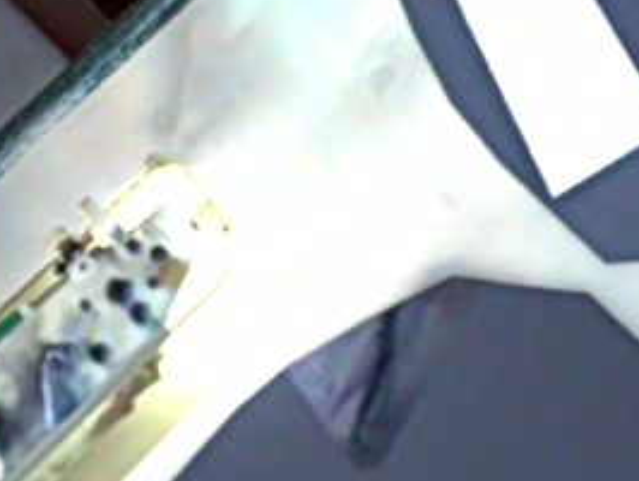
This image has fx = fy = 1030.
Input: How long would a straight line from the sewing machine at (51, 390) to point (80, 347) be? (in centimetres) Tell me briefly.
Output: The vector from the sewing machine at (51, 390) to point (80, 347) has a length of 3.4 centimetres.
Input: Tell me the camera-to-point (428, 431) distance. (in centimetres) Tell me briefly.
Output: The range from the camera to point (428, 431) is 92.0 centimetres.
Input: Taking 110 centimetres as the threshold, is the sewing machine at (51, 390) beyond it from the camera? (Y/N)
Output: N
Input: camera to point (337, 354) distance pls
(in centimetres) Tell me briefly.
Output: The distance from the camera to point (337, 354) is 92.0 centimetres.
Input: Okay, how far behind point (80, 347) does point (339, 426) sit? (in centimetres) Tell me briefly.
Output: Compared with point (80, 347), point (339, 426) is farther from the lens by 22.3 centimetres.
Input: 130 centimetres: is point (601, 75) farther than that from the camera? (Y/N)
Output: N
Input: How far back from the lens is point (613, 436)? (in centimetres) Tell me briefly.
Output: The z-distance from the camera to point (613, 436) is 93.0 centimetres.
